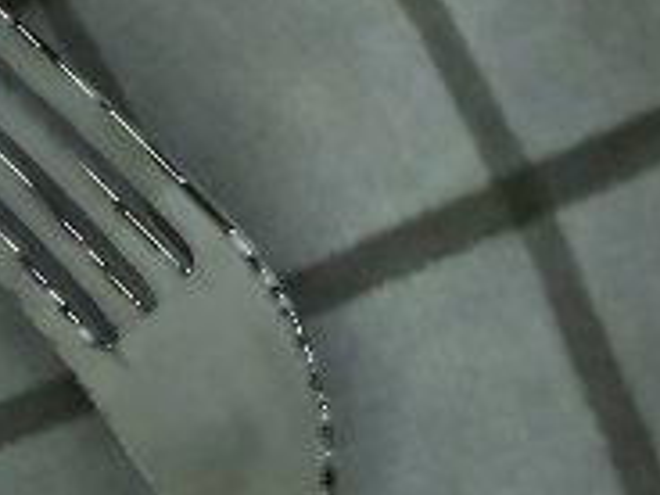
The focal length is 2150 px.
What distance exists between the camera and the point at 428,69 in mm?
191

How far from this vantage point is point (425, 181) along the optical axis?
0.20 m

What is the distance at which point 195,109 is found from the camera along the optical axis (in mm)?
205

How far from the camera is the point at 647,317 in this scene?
186 millimetres

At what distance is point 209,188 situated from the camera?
0.21 metres

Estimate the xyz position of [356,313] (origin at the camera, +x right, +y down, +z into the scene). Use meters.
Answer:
(0.002, 0.006, 0.203)

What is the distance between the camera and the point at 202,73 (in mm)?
203

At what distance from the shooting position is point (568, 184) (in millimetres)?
188

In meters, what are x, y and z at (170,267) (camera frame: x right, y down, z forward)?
(-0.014, 0.002, 0.190)

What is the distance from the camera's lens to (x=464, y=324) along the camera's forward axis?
0.20 m

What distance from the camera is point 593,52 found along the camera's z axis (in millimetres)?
183

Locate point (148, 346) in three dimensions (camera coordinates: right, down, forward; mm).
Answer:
(-16, 9, 193)
